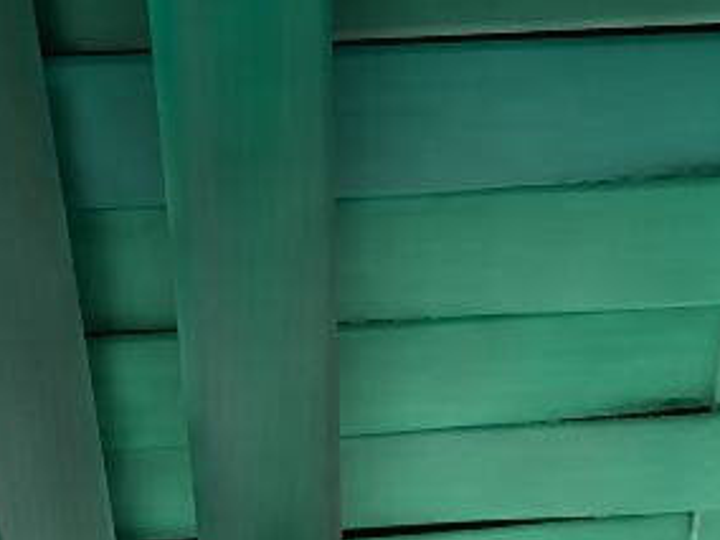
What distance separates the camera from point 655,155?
8.8 centimetres

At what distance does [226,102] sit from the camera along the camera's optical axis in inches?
2.68

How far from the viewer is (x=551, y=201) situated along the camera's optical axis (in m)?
0.09

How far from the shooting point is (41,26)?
0.08m

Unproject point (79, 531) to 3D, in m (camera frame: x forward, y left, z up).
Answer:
(0.092, 0.036, -0.034)

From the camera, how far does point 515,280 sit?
90mm

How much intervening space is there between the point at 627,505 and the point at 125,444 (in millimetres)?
69

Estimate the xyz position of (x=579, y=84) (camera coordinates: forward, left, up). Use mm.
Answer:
(84, -24, 20)

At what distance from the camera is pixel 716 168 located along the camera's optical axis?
0.09 metres

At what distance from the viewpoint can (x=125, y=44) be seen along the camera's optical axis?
0.274 ft

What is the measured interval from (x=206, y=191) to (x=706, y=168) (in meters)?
0.06

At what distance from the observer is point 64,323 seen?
3.40 inches

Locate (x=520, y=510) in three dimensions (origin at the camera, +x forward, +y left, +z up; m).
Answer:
(0.099, -0.023, -0.034)

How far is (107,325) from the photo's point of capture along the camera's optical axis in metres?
0.09
